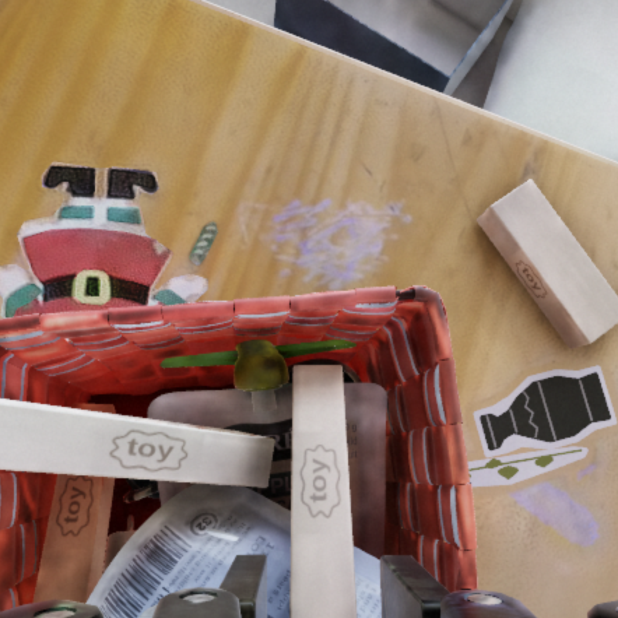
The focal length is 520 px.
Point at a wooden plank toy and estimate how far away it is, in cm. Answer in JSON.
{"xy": [541, 259], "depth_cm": 23.0}
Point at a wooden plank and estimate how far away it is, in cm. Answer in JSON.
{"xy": [320, 576], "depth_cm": 11.7}
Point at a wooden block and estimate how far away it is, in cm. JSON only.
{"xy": [141, 442], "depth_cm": 13.2}
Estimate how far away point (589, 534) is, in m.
0.23
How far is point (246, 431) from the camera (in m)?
0.17
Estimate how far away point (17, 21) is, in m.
0.23
